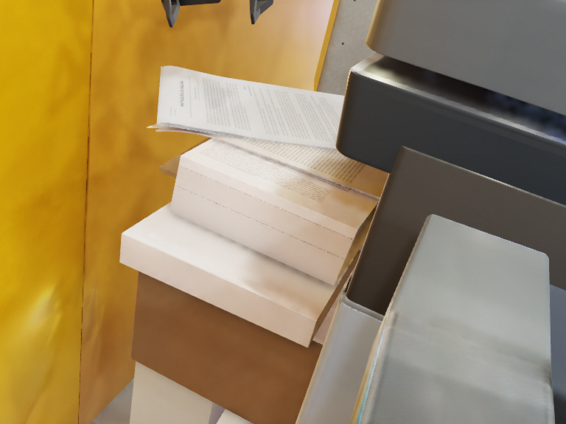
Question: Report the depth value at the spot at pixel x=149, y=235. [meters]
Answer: 0.601 m from the camera.

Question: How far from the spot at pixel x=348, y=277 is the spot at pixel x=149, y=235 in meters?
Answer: I'd say 0.253 m.

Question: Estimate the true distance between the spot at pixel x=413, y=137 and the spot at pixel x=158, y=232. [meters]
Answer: 0.326 m

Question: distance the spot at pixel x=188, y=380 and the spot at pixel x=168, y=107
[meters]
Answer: 0.347 m

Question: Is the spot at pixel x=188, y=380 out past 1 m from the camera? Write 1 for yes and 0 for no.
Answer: 0

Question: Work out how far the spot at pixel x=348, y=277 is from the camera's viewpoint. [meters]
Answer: About 0.683 m.

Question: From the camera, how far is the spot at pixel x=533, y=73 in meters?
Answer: Estimated at 0.361 m.

